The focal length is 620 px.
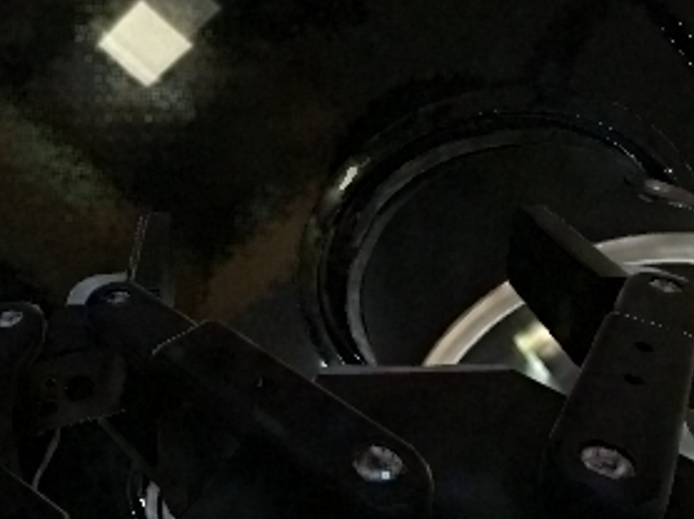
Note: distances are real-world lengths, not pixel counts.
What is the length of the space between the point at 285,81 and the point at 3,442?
10.68 inches

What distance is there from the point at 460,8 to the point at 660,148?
13.5cm

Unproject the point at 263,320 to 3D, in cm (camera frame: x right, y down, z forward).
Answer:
(-5.6, 3.6, 40.1)

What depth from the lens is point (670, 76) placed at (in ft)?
1.17

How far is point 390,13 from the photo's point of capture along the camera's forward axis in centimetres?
31.6

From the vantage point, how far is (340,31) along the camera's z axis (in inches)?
12.47

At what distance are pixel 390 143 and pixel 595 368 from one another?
261 millimetres

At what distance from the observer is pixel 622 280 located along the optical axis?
0.14m

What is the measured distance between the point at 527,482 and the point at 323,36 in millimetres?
273

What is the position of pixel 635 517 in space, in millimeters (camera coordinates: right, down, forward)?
(29, 26, 79)

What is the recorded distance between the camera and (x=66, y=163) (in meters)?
0.33

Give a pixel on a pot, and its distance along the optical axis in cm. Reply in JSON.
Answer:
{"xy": [405, 320], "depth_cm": 29.3}

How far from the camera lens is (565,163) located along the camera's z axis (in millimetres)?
316

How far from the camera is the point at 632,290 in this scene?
12.7 centimetres

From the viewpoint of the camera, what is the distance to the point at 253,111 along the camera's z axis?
1.086 ft
